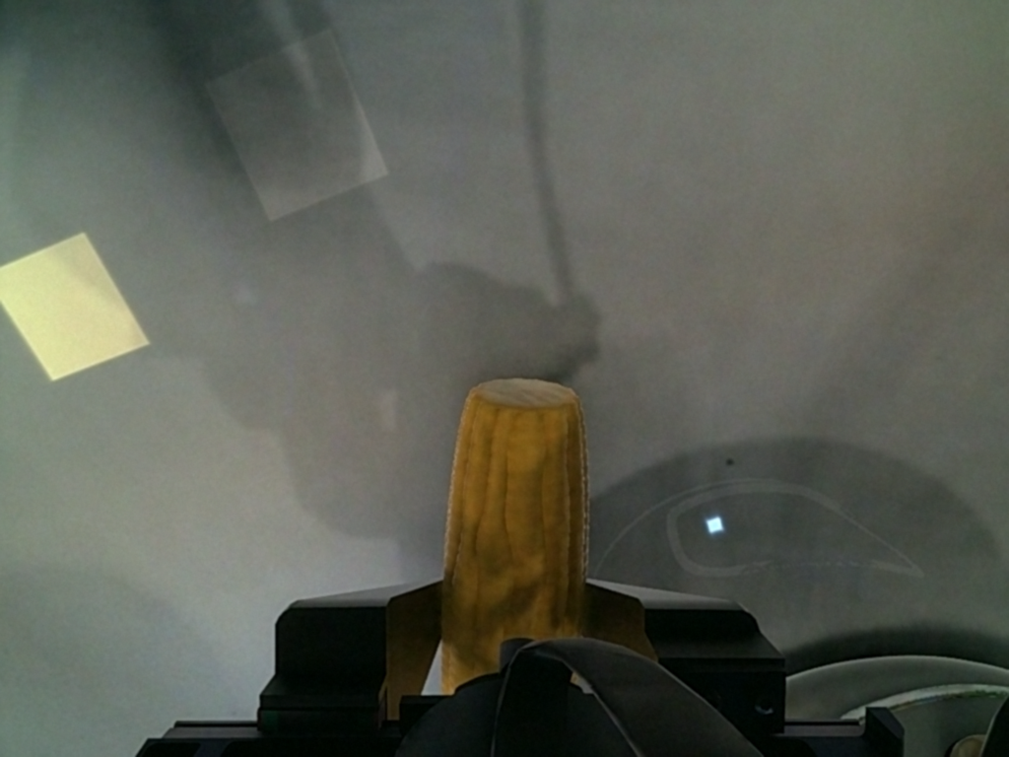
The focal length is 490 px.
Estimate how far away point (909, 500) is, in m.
0.217
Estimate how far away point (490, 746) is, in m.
0.084
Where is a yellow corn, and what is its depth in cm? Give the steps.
Position in the image: (507, 539)
Opposite edges: (445, 534), (588, 542)
Apparent size = sqrt((588 - 445)**2 + (542 - 534)**2) = 143 px
True size ~ 4.8 cm
Depth = focal length * true size / apparent size = 490 * 4.8 / 143 = 16.4 cm
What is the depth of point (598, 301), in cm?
19.2
